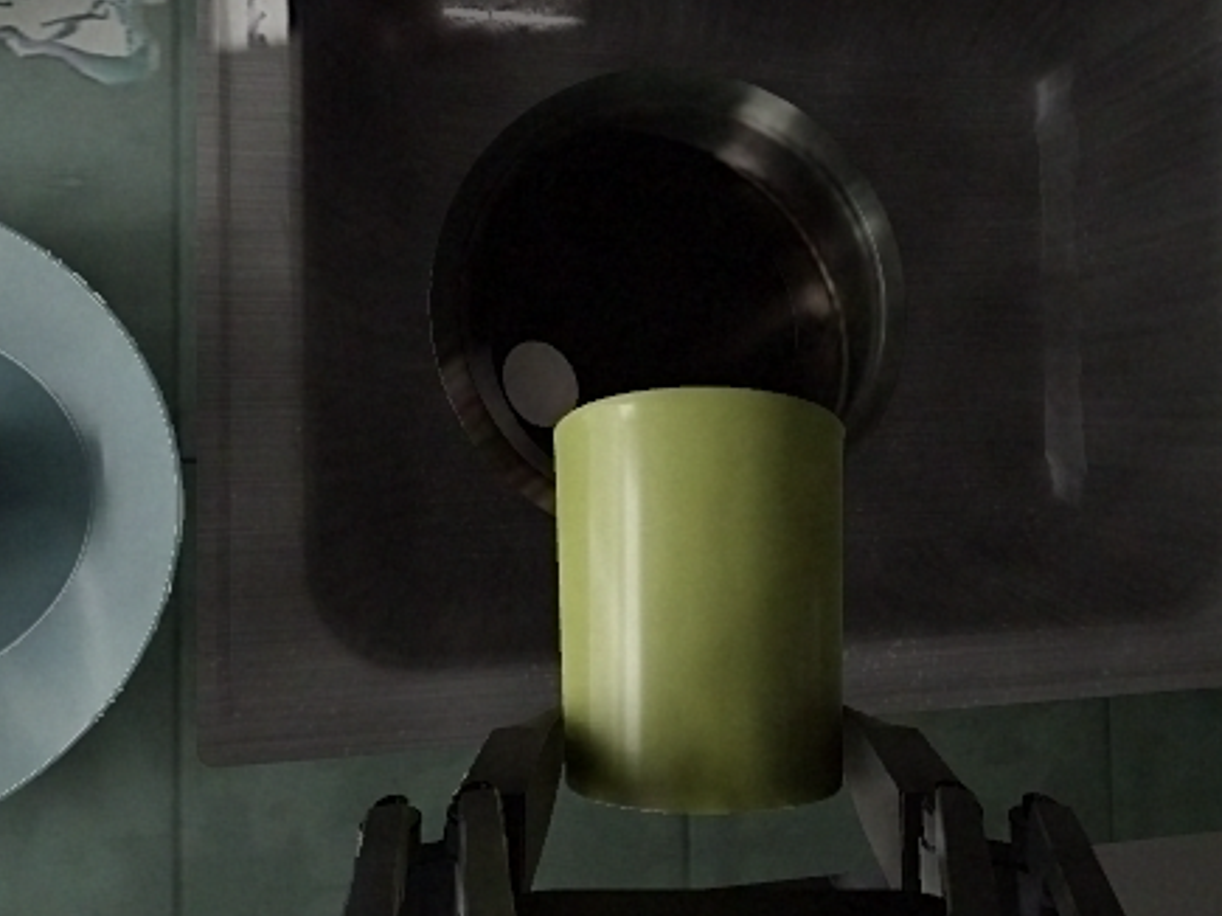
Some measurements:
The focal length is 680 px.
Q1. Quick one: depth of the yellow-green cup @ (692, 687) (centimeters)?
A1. 13.8 centimeters

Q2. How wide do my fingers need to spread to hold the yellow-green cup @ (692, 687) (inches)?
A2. 2.6 inches

